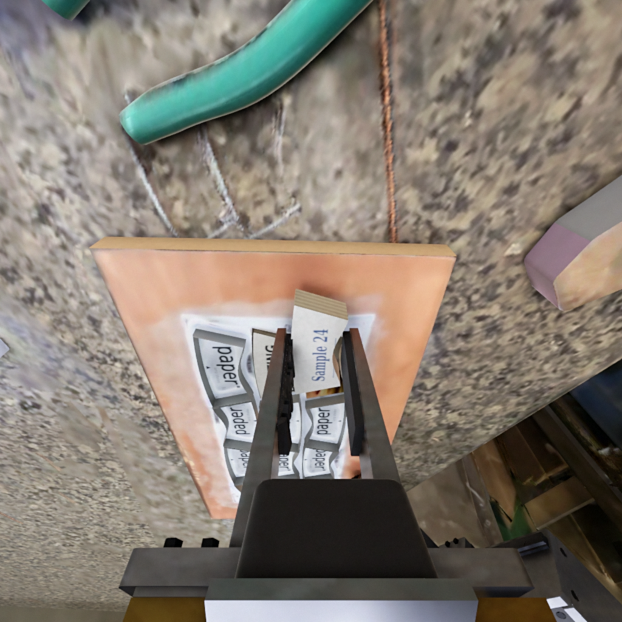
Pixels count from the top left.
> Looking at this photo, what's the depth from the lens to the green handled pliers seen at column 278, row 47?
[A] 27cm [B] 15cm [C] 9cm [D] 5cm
[C] 9cm
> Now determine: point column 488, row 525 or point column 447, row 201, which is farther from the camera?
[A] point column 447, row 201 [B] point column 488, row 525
[B] point column 488, row 525
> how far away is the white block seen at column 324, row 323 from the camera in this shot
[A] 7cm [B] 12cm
[B] 12cm
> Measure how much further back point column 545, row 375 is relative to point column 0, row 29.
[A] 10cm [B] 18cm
[A] 10cm
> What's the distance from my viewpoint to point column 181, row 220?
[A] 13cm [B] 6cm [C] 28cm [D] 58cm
[A] 13cm
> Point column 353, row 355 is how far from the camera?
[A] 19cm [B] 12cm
[B] 12cm
